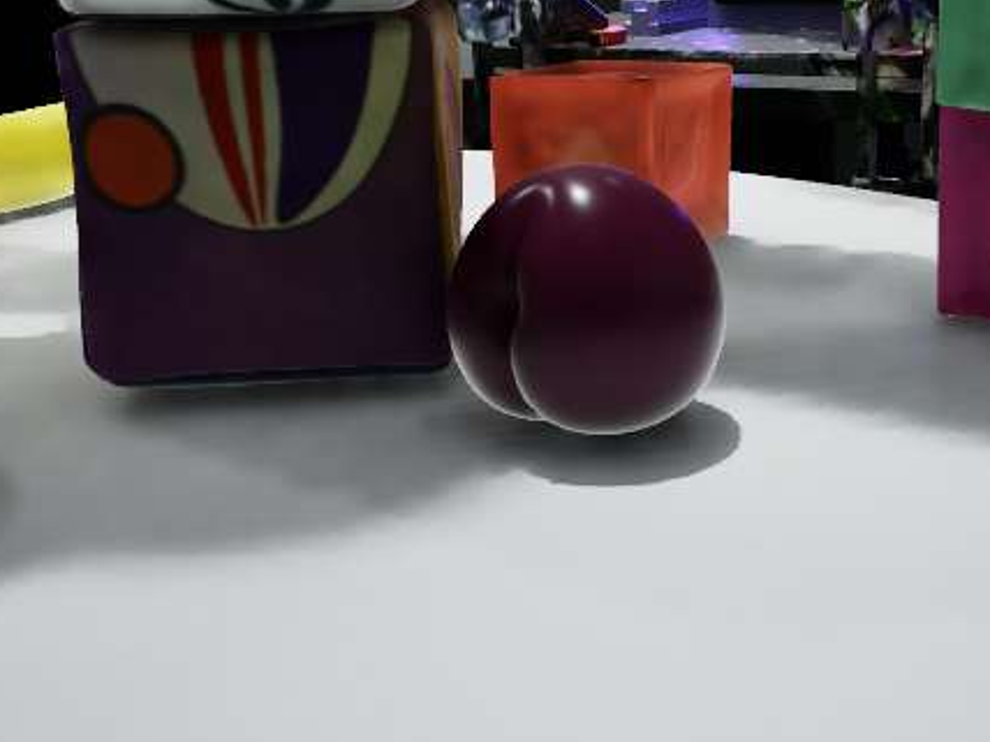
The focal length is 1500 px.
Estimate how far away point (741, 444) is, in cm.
28.0
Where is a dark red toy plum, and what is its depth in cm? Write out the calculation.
Location: (584, 257)
Opposite edges: (455, 264), (723, 331)
Apparent span = √((723 − 455)² + (331 − 264)²) = 276 px
Physical span ≈ 5.2 cm
Depth = focal length × physical span / apparent span = 1500 × 5.2 / 276 = 28.3 cm
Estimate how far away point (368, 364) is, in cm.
31.5
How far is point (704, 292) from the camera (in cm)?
27.7
